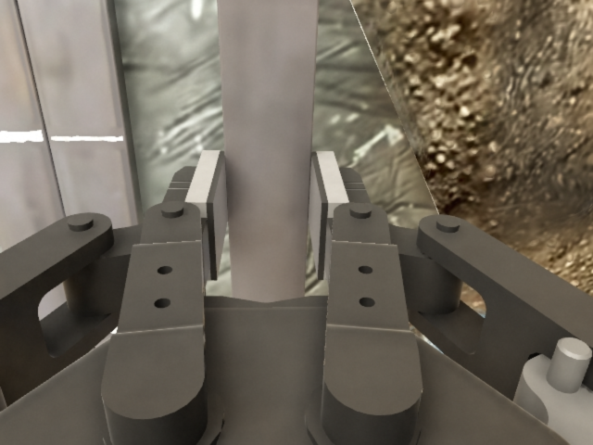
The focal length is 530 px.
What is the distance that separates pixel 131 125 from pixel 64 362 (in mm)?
94

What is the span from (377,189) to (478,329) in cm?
9.1

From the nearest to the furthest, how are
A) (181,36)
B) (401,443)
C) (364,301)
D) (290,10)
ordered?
(401,443) < (364,301) < (290,10) < (181,36)

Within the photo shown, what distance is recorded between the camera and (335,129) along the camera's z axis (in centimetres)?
18.4

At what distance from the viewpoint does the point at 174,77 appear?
0.171 m

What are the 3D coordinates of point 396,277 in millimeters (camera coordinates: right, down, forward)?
(16, 9, 88)

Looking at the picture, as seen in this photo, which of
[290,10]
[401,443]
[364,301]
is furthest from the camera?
[290,10]

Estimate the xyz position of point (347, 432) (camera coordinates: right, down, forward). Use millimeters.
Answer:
(6, 25, 62)

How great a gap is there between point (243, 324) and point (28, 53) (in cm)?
11.9

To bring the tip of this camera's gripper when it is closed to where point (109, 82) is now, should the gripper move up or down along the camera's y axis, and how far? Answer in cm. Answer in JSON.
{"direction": "up", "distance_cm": 3.3}

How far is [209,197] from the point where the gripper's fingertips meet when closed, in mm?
33

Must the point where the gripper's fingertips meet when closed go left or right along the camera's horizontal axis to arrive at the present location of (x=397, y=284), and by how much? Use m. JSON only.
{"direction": "right", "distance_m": 0.025}

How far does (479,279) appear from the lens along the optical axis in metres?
0.100

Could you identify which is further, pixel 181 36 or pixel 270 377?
pixel 181 36

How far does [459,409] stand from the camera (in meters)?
0.071

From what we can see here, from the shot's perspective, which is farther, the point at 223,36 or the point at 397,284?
the point at 223,36

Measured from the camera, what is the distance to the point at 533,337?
91 mm

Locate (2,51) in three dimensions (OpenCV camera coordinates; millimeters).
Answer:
(-86, -50, 154)

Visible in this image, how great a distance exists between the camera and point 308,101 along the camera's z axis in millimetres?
141

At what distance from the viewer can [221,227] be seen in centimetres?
14.4

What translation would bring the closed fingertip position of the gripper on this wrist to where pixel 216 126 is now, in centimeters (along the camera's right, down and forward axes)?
(-1.9, -2.3, 2.5)

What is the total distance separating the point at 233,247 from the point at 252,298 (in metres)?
0.022

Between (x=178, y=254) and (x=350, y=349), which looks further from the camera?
(x=178, y=254)

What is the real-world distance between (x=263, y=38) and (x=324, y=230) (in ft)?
0.164

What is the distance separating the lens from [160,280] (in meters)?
0.085

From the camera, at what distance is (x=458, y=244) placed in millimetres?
108

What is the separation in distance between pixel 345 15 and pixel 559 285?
10.7 cm
